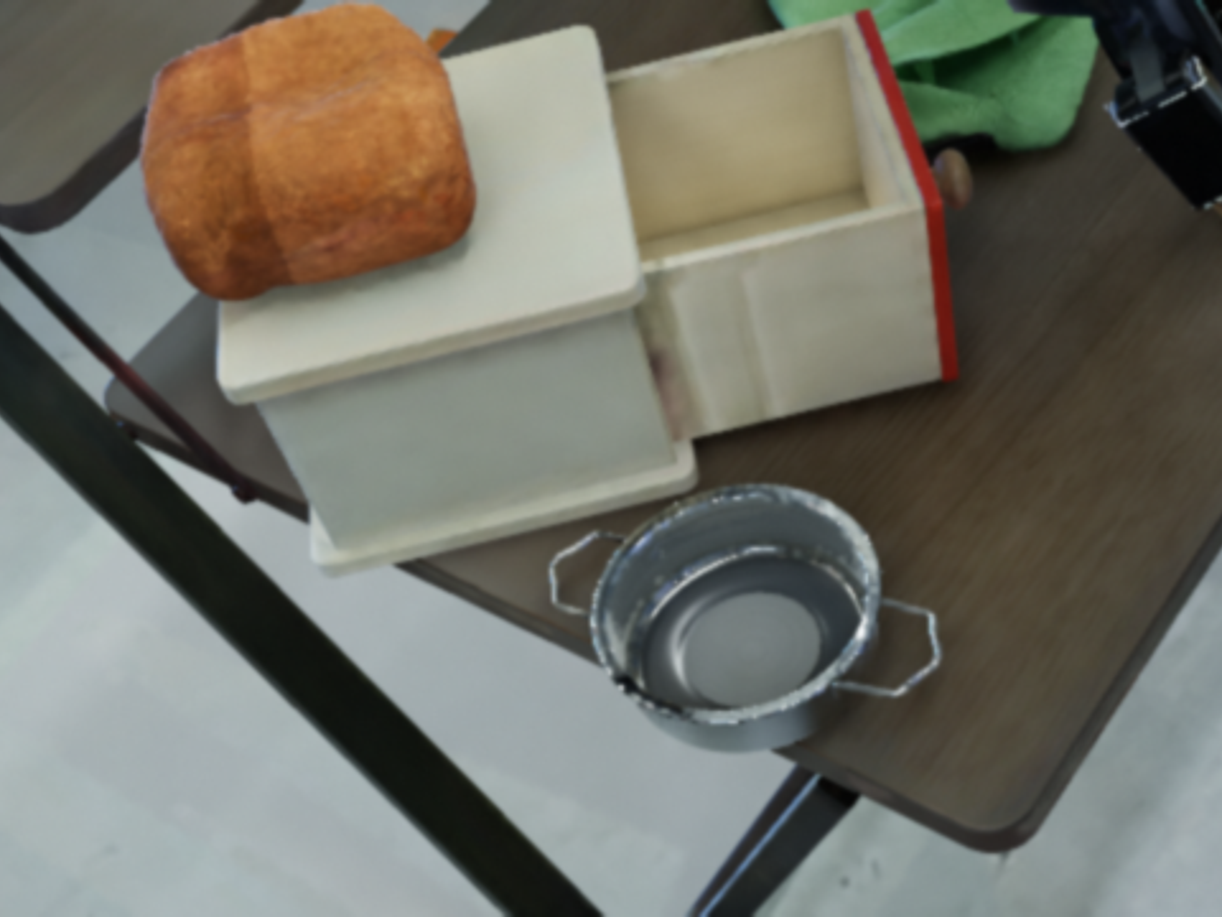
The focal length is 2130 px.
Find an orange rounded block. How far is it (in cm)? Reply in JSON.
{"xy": [278, 189], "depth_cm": 69.9}
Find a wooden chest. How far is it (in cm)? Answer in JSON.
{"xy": [813, 217], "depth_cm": 85.7}
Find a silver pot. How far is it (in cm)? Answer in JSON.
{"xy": [739, 571], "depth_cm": 76.2}
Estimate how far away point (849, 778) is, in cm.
70.3
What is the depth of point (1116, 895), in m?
1.406
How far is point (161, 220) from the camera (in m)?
0.713
